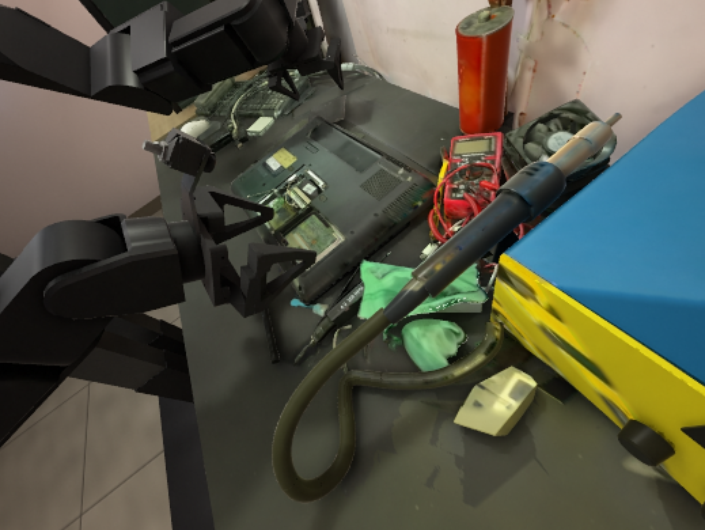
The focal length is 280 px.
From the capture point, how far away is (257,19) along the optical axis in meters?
0.363

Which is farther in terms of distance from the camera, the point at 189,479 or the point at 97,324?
the point at 189,479

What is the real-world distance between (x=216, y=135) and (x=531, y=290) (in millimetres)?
833

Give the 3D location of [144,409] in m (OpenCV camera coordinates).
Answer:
(-0.948, 0.657, 1.295)

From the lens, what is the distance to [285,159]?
1.786 feet

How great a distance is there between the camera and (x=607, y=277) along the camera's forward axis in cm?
17.5

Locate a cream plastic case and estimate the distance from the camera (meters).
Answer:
(488, 405), 0.256 meters

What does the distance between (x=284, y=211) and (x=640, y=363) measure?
45.5 centimetres

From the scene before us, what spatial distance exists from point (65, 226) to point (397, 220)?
334mm

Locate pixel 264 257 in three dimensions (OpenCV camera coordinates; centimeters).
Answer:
(-7.1, -0.6, 22.7)

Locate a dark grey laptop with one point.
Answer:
(341,220)

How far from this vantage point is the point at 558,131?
1.042 ft

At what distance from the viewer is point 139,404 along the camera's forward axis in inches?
51.96

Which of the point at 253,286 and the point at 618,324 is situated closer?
the point at 618,324

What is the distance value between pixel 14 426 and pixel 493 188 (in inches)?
20.41

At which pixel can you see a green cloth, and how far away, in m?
[428, 334], 0.301 m

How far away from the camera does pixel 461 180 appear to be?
1.267 ft

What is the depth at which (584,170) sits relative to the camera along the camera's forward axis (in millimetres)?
308

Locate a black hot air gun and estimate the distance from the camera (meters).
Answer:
(539, 178), 0.222 meters

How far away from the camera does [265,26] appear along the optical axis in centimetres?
37.4

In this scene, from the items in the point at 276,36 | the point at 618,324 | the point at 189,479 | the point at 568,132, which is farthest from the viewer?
the point at 189,479

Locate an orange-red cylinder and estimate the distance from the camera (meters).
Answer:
(484,40), 0.331 meters
